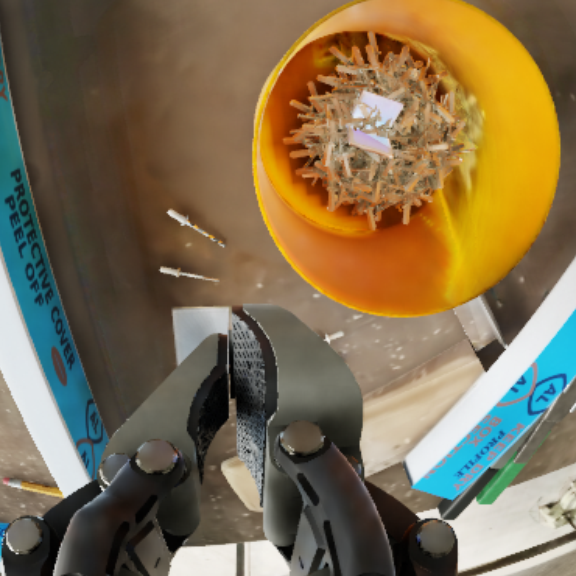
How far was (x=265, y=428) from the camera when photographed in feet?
0.290

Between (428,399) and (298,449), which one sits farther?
(428,399)

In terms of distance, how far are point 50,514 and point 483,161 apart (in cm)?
21.9

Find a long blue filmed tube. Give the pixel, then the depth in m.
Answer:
(548, 372), 0.248 m

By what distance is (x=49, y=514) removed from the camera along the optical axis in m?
0.076

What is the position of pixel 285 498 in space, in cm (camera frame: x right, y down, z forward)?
(0.1, 4.2, 8.3)

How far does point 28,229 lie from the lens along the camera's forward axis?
212mm

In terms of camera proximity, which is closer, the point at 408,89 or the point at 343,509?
the point at 343,509

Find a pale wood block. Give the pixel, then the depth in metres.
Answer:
(446, 383), 0.285 metres

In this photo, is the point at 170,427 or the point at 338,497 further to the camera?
the point at 170,427

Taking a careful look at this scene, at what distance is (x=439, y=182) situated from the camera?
20.9 centimetres

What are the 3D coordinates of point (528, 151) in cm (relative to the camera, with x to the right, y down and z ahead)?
(10.2, -5.6, 16.5)

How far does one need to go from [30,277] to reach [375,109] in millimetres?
193

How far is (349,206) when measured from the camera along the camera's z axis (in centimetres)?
24.0

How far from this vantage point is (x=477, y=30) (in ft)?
0.451

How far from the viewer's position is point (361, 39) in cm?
20.0

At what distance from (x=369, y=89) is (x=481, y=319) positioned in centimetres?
17.2

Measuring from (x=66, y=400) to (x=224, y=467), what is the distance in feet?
0.443

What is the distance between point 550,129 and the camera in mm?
147
